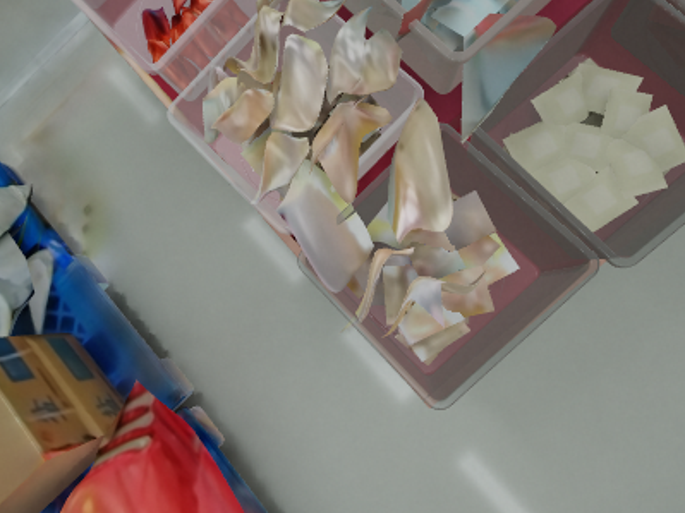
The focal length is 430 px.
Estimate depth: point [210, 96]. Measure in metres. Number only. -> 0.649
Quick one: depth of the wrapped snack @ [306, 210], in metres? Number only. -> 0.626
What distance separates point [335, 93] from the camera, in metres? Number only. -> 0.643
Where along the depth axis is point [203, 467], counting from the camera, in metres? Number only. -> 1.137
